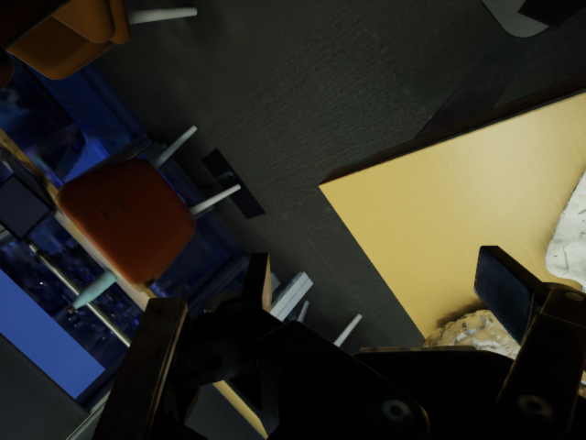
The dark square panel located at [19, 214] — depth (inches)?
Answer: 67.4 inches.
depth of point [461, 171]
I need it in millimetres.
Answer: 336 millimetres.
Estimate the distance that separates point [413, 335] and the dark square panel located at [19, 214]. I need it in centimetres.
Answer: 197.2 centimetres.
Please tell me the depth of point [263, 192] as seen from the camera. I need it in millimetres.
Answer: 1985 millimetres.
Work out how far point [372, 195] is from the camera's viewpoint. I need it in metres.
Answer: 0.424 metres.
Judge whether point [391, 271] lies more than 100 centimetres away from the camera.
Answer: No.
